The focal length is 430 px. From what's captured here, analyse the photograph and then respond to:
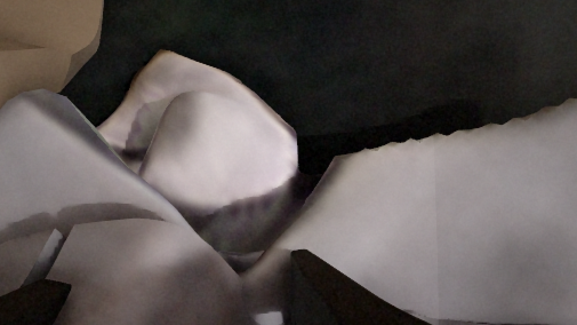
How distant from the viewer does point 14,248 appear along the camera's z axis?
0.06m

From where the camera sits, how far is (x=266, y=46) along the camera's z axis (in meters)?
0.11

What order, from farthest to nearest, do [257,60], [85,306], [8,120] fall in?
[257,60]
[8,120]
[85,306]

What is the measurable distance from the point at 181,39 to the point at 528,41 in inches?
3.34

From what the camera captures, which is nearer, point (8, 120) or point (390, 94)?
point (8, 120)

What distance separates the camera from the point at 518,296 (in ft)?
0.27

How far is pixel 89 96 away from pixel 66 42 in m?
0.04

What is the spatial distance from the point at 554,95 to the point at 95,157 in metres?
0.11

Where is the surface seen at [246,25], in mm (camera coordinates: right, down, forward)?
(-11, -34, 110)

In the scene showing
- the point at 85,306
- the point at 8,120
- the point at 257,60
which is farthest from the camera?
the point at 257,60

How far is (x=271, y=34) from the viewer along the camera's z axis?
0.11m

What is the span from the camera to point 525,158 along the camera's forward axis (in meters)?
0.09

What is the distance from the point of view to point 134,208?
7.2 cm

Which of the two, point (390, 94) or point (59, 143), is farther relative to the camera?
point (390, 94)

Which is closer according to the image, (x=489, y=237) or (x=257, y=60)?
(x=489, y=237)

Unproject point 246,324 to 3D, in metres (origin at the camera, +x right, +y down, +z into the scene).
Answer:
(-0.007, 0.025, 0.065)

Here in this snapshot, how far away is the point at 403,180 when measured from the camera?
0.297 ft

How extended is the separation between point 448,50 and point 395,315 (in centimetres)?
8.6

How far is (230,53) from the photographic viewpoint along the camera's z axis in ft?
0.37

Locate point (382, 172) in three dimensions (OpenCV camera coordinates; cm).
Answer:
(1.9, 0.2, 9.1)

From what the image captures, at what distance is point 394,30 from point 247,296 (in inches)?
2.98

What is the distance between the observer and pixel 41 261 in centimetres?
5.7
